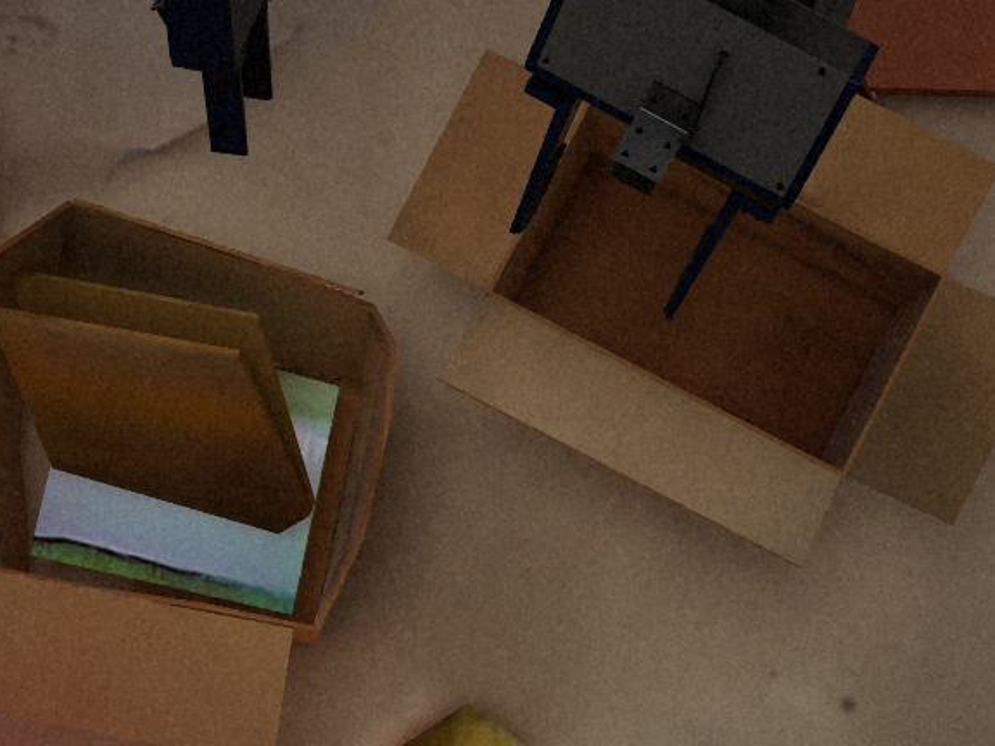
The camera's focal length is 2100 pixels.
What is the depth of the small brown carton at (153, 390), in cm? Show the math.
Physical size ≈ 24.5 cm
Endpoints: (1, 346), (295, 432)
Size in pixels = sqrt((295 - 1)^2 + (432 - 346)^2) = 306 px
Distance from the camera = focal length * physical size / size in pixels = 2100 * 24.5 / 306 = 168.1 cm
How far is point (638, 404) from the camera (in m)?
1.649
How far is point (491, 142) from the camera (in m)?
1.692
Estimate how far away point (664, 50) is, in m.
1.032
